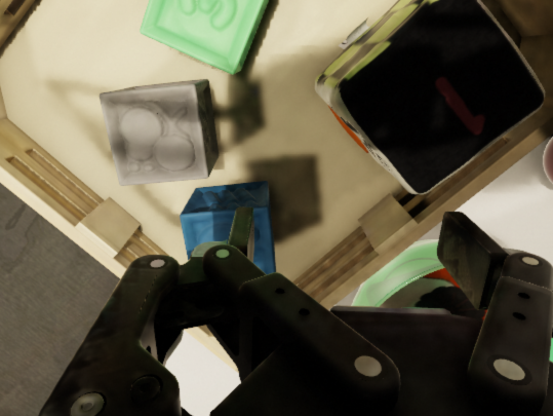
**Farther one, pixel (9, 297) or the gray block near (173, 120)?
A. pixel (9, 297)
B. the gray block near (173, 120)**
A. pixel (9, 297)

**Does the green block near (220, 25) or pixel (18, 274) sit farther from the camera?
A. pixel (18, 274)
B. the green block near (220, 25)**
A. pixel (18, 274)

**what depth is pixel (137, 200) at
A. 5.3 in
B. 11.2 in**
B. 11.2 in

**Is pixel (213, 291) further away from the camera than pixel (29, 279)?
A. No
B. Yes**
A. No

